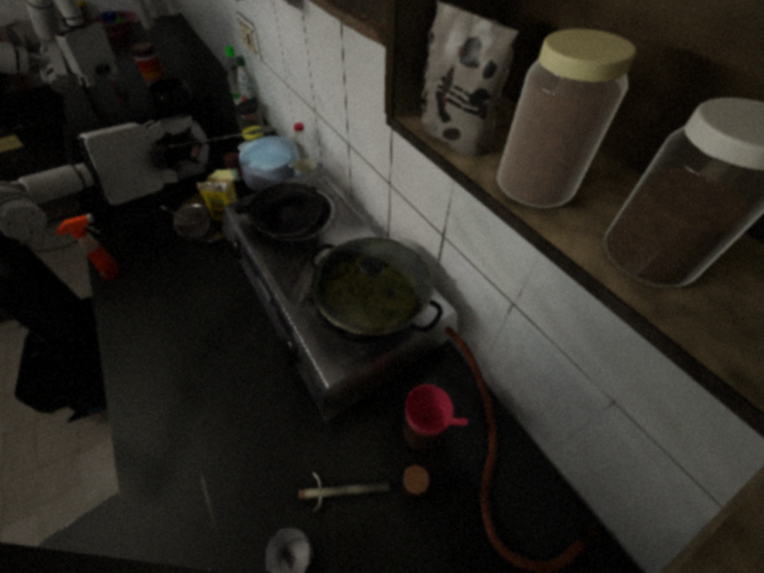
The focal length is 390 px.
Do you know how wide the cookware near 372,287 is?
25.2cm
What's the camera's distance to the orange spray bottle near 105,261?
109.0cm
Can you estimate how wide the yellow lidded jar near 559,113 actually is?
7.7cm
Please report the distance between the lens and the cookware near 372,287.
77.0cm
